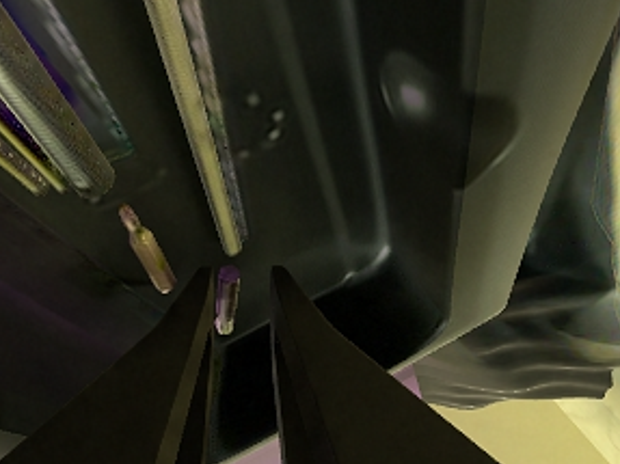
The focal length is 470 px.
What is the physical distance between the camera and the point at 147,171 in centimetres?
8.6

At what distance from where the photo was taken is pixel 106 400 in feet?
0.188

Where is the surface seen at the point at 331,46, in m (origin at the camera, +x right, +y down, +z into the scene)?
(0.003, -0.033, 0.084)

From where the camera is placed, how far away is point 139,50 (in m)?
0.069

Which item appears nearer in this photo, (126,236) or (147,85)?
(147,85)

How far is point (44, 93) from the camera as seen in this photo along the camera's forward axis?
2.34 inches

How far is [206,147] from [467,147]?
42 millimetres

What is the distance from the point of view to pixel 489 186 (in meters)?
0.085

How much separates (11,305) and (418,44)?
0.087m

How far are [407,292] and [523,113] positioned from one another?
7.9 centimetres

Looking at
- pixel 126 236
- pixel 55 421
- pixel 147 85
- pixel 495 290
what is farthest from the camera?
pixel 495 290

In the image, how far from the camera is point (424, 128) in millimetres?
83

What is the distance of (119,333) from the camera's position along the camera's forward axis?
0.118m

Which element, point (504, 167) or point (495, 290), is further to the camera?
point (495, 290)

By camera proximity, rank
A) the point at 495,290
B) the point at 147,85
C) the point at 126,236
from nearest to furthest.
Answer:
1. the point at 147,85
2. the point at 126,236
3. the point at 495,290

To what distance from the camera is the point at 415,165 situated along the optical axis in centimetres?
9.5

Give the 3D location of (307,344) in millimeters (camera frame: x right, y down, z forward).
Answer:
(-1, 18, 75)

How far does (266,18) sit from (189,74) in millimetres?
16

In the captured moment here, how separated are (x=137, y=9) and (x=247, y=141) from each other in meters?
0.032

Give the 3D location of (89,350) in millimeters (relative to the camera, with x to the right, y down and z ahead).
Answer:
(-53, 28, 107)

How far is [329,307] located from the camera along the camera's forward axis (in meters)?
0.150

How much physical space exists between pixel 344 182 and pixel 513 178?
3.8 centimetres
